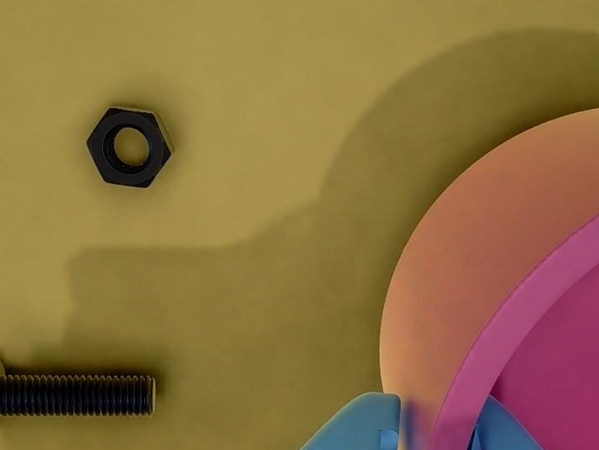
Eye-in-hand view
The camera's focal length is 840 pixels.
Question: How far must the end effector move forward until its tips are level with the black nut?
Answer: The black nut: 2.1 inches.

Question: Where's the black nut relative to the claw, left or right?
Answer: Left for the black nut.

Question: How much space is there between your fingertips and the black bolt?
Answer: The black bolt is 3.1 inches away.

